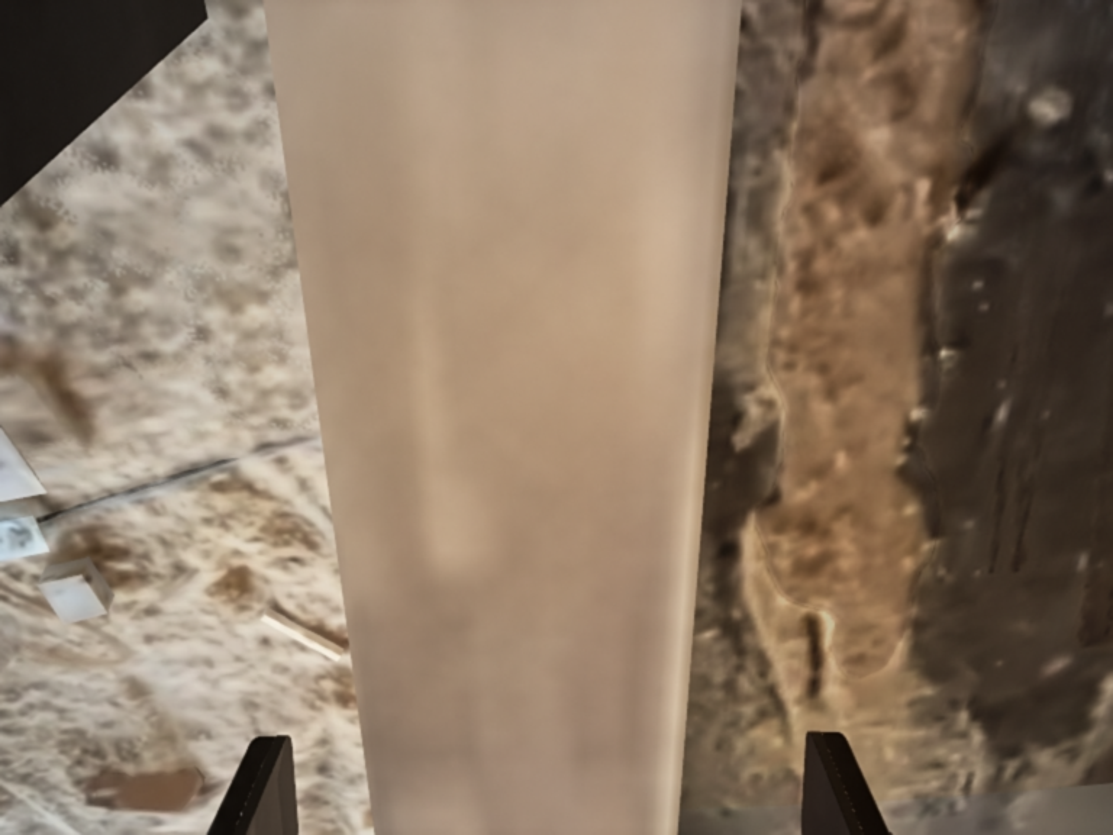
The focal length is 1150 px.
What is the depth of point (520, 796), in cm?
19.1
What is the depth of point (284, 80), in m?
0.13
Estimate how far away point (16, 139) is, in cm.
54.1
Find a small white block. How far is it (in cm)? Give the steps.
Location: (80, 584)
Opposite edges: (58, 563), (93, 617)
Apparent span = √((93 − 58)² + (617 − 563)²) = 64 px
True span ≈ 7.2 cm
Distance from the camera = focal length × true span / apparent span = 1150 × 7.2 / 64 = 129.4 cm
